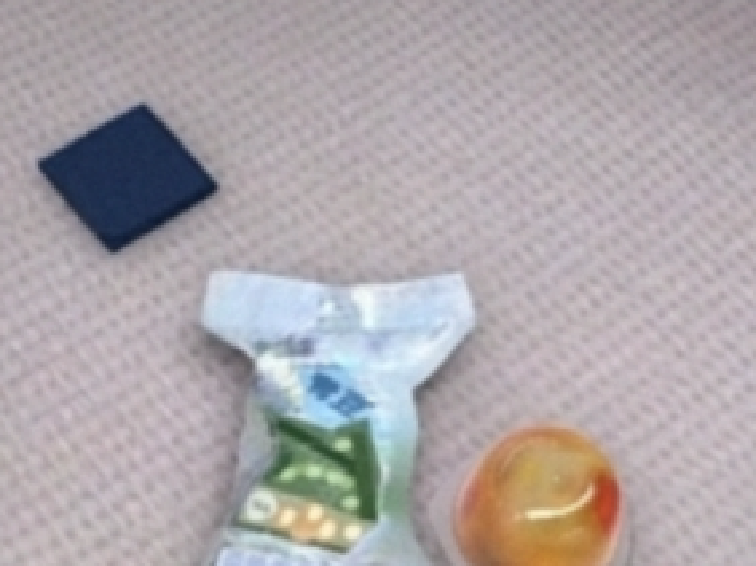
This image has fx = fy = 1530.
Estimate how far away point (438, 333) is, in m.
0.705
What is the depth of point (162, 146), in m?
0.771
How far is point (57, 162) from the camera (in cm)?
76.3
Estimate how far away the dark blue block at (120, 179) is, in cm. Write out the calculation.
Real size ≈ 6.7 cm
Endpoints: (72, 209), (181, 144)
Size in the image = sqrt((181 - 72)^2 + (209 - 144)^2) = 127 px
Distance from the camera = focal length * real size / size in the image = 1530 * 6.7 / 127 = 80.7 cm
